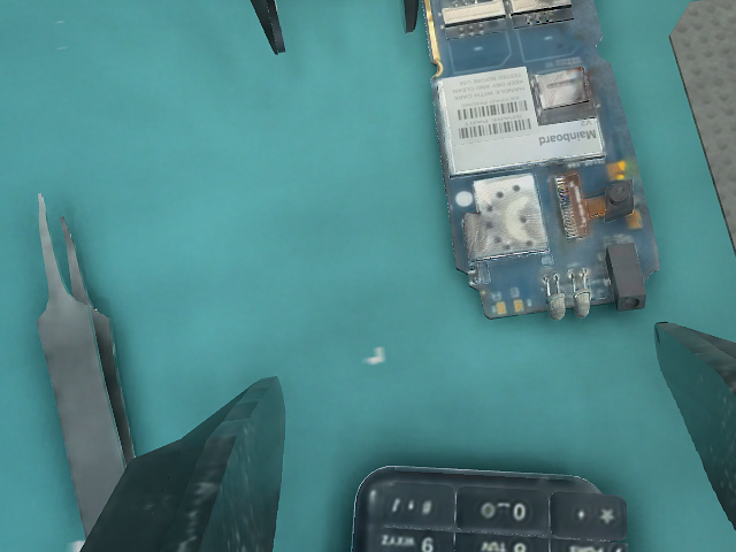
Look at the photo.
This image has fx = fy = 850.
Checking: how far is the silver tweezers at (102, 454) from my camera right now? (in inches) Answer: 7.7 inches
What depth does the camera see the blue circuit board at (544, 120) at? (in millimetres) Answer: 223 millimetres
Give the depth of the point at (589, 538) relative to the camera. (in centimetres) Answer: 17.0 centimetres
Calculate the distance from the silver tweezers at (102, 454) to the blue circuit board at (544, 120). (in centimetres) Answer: 13.8 centimetres
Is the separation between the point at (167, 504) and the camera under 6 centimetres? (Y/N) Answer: N
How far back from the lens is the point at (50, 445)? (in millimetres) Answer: 209 millimetres
